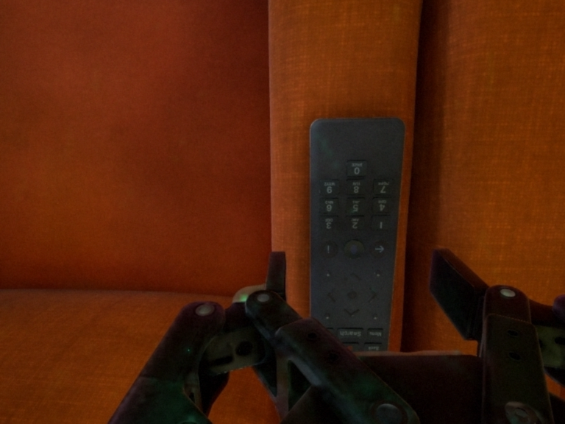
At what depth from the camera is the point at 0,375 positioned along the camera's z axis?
287 mm

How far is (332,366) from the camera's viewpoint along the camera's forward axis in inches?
3.23

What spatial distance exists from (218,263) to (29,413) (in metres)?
0.216

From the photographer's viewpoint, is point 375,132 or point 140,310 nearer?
point 375,132

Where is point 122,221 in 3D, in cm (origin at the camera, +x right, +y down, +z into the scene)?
(-19.0, 1.1, 43.1)

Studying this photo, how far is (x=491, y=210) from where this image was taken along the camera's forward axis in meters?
0.205

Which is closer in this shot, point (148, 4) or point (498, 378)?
point (498, 378)

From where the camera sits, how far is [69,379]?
11.12 inches

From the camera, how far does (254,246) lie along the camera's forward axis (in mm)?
425

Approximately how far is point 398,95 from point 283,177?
7.9cm

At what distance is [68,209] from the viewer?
1.428 feet

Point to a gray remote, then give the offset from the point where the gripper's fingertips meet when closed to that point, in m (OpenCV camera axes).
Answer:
(348, 202), offset (-0.001, -0.029, 0.011)

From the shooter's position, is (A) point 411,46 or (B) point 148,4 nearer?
(A) point 411,46

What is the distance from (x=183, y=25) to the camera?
398 millimetres

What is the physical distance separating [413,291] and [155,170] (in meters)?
0.306

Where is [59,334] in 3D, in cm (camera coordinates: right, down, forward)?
(-20.3, 11.2, 33.0)

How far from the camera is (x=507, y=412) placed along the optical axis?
0.229ft

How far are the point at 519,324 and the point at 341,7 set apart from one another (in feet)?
0.561
